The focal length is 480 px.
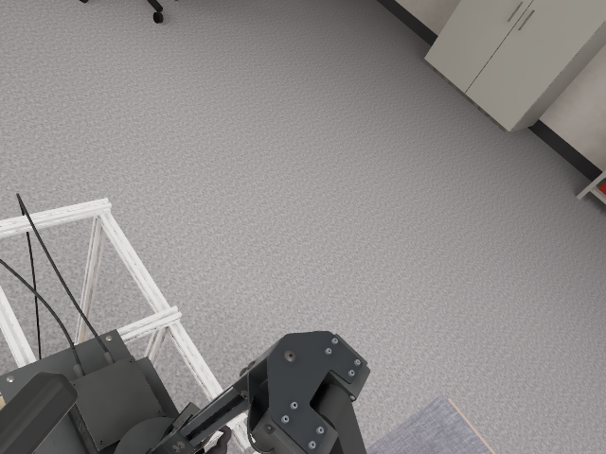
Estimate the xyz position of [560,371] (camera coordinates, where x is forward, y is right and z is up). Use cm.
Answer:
(199.8, 107.4, -60.3)

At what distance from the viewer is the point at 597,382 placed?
2.047m

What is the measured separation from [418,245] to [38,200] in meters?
1.532

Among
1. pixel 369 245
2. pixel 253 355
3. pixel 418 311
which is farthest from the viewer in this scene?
pixel 369 245

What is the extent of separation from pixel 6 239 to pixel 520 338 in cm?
195.5

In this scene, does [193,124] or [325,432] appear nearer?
[325,432]

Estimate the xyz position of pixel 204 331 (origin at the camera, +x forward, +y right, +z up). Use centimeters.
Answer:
(146.2, -30.2, -32.0)

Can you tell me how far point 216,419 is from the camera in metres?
0.425

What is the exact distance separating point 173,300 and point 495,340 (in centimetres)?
130.8

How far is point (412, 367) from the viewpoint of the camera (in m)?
1.695

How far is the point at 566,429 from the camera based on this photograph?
1791 millimetres

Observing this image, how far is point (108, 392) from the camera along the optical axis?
1.971ft

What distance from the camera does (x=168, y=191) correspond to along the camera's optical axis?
1790mm

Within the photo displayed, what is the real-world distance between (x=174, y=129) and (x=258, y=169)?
397 mm

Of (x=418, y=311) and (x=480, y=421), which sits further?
(x=418, y=311)

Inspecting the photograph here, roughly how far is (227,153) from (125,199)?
1.779ft

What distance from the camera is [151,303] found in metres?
0.817

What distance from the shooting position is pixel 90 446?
0.568 metres

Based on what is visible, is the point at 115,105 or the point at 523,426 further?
the point at 115,105

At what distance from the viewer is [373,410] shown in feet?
4.965

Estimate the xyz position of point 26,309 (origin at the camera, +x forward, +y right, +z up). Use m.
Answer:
(1.292, -0.748, -0.224)

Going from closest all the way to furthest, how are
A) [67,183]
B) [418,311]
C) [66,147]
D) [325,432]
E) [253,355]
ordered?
1. [325,432]
2. [253,355]
3. [67,183]
4. [66,147]
5. [418,311]

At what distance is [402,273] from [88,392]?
157.8 centimetres
